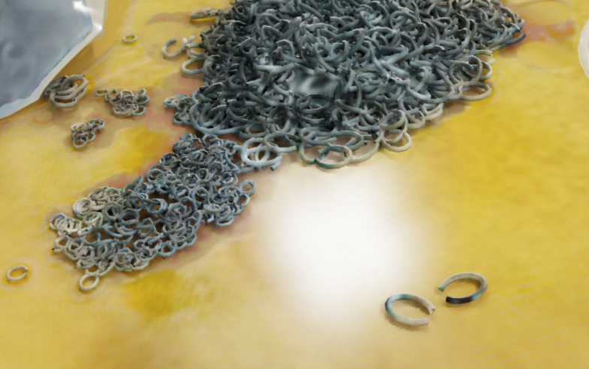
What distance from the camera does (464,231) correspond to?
12.43 inches

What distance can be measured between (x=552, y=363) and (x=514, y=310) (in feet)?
0.085

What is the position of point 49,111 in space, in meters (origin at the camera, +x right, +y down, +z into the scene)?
(-0.132, -0.039, 0.416)

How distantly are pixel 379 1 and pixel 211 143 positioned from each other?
12.1 cm

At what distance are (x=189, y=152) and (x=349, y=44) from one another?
96mm

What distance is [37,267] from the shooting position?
1.080 feet

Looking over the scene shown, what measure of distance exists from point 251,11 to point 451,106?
0.128 metres

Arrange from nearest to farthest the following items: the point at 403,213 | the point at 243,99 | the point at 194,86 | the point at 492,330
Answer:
the point at 492,330
the point at 403,213
the point at 243,99
the point at 194,86

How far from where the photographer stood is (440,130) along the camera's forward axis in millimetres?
367

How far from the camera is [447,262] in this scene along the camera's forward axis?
30.4 centimetres

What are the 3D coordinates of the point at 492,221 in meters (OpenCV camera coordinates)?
(0.084, 0.016, 0.318)

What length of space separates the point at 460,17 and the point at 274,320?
0.693 ft

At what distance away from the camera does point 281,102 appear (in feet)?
1.265

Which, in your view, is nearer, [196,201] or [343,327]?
[343,327]

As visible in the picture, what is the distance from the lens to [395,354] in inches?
10.82

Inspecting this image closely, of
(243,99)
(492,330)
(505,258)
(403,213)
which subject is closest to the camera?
(492,330)

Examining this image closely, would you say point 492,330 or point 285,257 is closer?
point 492,330

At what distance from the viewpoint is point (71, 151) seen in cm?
38.7

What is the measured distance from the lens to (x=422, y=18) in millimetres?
408

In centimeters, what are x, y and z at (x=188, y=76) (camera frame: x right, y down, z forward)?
(-5.9, -6.0, 42.6)

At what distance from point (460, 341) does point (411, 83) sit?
155mm

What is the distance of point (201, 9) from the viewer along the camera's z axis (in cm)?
48.0
